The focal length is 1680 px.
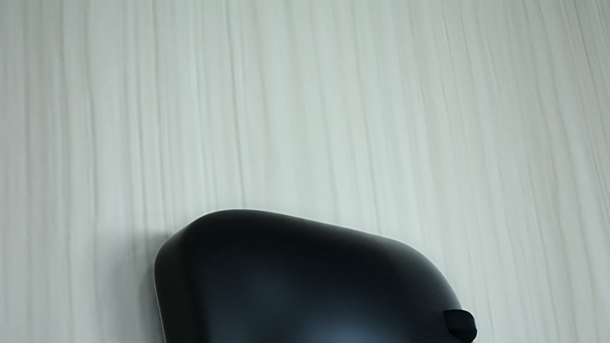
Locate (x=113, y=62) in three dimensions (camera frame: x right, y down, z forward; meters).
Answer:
(-0.051, -0.029, 0.447)

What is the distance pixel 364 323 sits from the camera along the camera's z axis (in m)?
0.408

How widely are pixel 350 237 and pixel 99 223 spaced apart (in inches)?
2.50

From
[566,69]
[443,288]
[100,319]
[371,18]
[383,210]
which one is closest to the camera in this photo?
[100,319]

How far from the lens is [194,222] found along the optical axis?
411mm

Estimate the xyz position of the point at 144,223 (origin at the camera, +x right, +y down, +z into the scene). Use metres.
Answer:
(-0.041, 0.013, 0.428)

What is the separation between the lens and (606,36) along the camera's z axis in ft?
2.075

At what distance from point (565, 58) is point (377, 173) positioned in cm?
13.3

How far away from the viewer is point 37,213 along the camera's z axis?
15.98 inches

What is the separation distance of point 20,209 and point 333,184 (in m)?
0.113

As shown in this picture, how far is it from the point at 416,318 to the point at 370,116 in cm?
10.3

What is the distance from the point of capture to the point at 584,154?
585mm

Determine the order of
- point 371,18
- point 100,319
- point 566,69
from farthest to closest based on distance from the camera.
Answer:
point 566,69, point 371,18, point 100,319

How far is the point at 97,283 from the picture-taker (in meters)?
0.409

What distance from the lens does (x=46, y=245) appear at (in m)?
0.403

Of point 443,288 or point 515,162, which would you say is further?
point 515,162

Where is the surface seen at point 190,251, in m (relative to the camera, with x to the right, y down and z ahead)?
(-0.027, 0.019, 0.403)

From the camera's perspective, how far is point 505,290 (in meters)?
0.519

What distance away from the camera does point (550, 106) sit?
584 millimetres

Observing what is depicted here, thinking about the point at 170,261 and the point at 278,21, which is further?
the point at 278,21

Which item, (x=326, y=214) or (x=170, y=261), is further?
(x=326, y=214)

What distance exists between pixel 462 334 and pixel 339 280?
0.049 metres

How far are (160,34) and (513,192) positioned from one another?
0.466 ft
